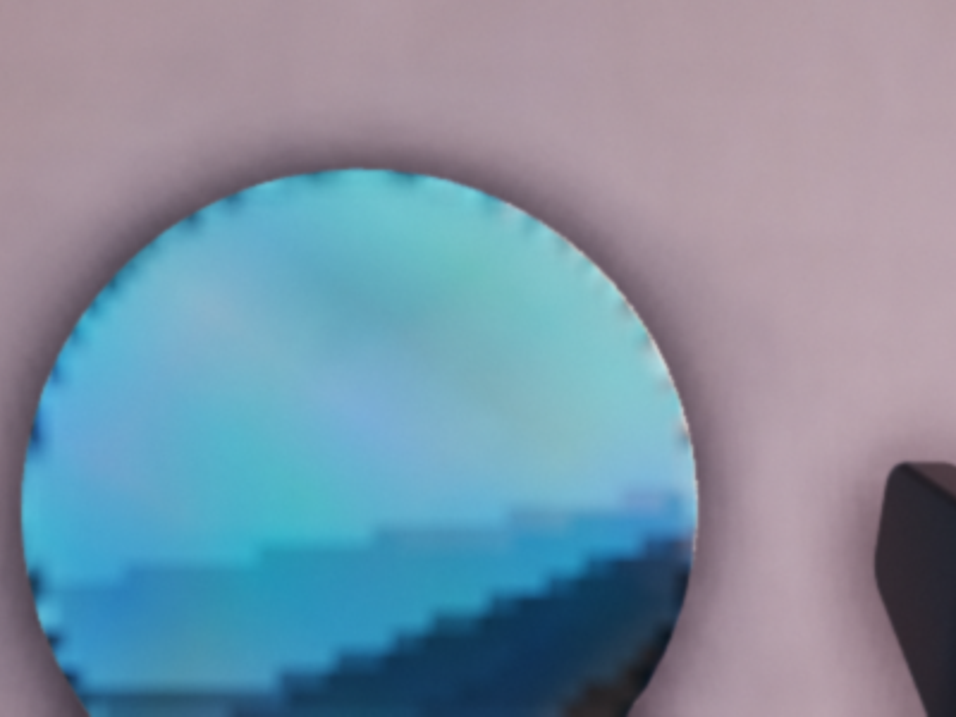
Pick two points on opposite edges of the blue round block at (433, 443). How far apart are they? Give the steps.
Actual size: about 5.0 cm
Edge pixels: (28, 443), (690, 443)
Size in pixels = 690 - 28 = 662 px
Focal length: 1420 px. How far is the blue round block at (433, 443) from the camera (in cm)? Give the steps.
Distance = focal length * actual size / size in pixels = 1420 * 5.0 / 662 = 10.7 cm
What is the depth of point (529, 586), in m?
0.11
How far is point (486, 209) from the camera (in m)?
0.11
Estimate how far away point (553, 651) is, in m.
0.11
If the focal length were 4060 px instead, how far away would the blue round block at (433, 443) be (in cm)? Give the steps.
Distance = focal length * actual size / size in pixels = 4060 * 5.0 / 662 = 30.7 cm
